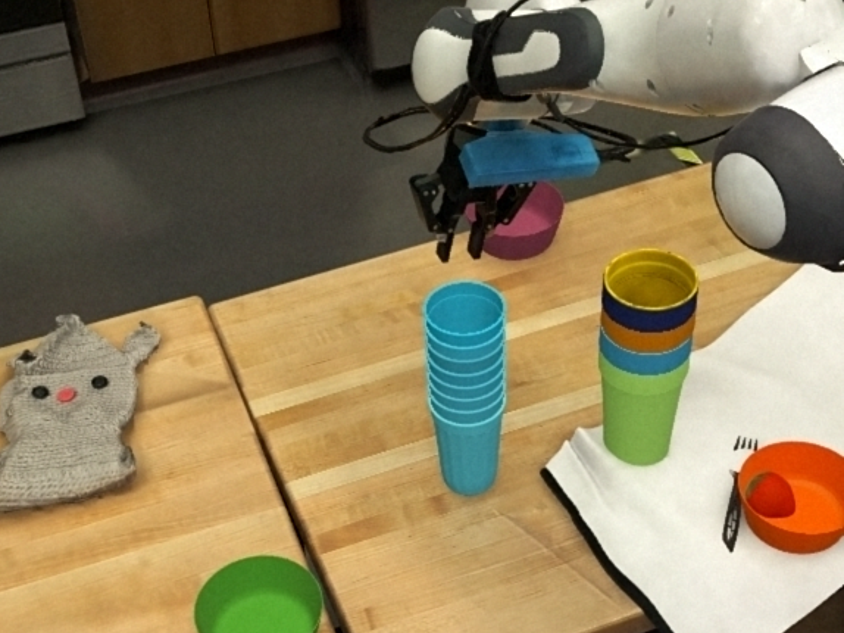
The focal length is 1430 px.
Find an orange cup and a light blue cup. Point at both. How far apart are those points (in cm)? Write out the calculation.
Orange cup: at (637, 337), depth ≈ 132.5 cm
Light blue cup: at (471, 323), depth ≈ 136.8 cm
Gap across the image ≈ 15.2 cm
Depth gap = 136.8 − 132.5 = 4.3 cm
Total distance = √(gap across the image² + depth gap²) = √(15.2² + 4.3²) = 15.8 cm
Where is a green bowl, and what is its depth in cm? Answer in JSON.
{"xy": [263, 610], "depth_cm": 136.7}
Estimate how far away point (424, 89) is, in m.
1.253
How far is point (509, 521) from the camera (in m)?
1.432
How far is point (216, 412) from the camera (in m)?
1.571
